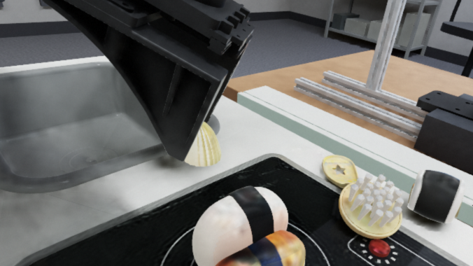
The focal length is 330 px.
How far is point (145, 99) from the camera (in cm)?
21.0
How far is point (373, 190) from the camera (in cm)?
19.7
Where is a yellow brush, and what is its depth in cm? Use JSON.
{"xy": [379, 206], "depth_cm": 19.0}
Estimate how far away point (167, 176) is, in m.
0.241
